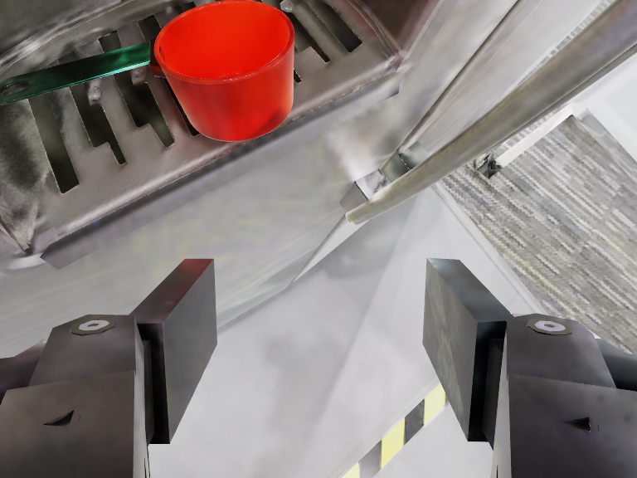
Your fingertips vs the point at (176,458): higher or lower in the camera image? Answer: higher
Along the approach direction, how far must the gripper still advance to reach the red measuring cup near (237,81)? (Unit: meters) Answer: approximately 0.101 meters
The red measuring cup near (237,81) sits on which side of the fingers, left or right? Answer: left
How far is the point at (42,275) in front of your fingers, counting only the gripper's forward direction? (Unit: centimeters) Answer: approximately 13.2 centimeters
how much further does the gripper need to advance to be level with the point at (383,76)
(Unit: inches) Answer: approximately 7.2 inches
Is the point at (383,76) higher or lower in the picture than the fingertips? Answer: higher
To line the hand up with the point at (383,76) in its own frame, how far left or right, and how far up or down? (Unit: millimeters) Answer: 34 millimeters right; 58 millimeters up
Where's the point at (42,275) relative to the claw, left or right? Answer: left
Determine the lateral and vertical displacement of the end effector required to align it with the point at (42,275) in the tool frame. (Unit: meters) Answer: 0.134 meters left; 0.038 meters down
